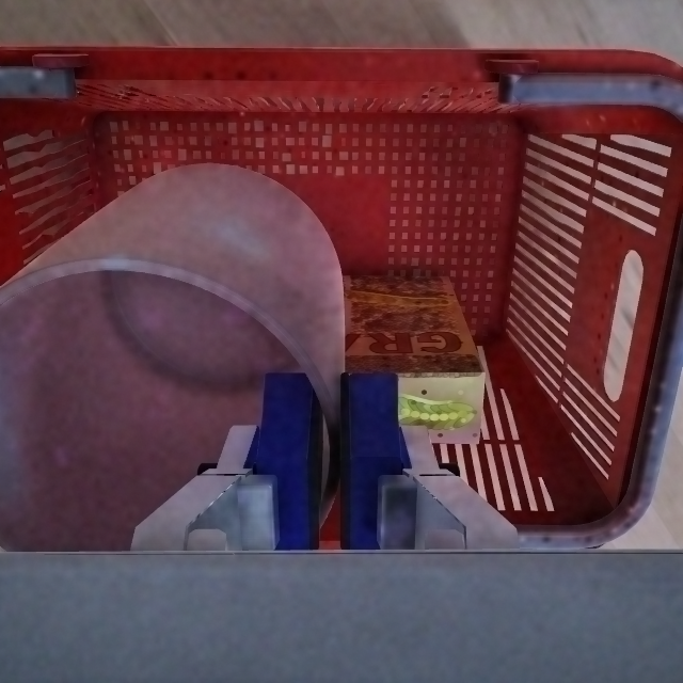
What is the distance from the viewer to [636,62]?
234 millimetres

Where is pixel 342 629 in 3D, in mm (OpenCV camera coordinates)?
(0, 32, 84)

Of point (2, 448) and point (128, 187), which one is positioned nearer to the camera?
point (2, 448)

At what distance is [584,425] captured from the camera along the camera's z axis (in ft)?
1.086

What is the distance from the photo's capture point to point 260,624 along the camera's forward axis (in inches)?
3.32

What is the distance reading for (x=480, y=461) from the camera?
0.352m

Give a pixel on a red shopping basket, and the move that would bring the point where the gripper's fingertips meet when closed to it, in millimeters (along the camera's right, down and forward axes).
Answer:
(568,79), offset (71, -94, 65)

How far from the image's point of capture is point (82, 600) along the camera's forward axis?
0.288 ft

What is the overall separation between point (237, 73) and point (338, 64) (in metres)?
0.032

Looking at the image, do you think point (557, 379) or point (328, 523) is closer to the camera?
point (328, 523)

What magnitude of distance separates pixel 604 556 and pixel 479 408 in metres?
0.210

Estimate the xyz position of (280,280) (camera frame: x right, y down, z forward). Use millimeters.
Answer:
(-12, -12, 151)

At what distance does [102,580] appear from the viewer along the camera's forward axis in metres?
0.091

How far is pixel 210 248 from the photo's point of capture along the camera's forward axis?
0.473ft

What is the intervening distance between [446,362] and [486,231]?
120 millimetres

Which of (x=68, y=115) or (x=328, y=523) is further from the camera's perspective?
(x=68, y=115)

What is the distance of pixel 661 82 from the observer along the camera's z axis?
0.229m

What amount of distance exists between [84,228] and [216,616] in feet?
0.317
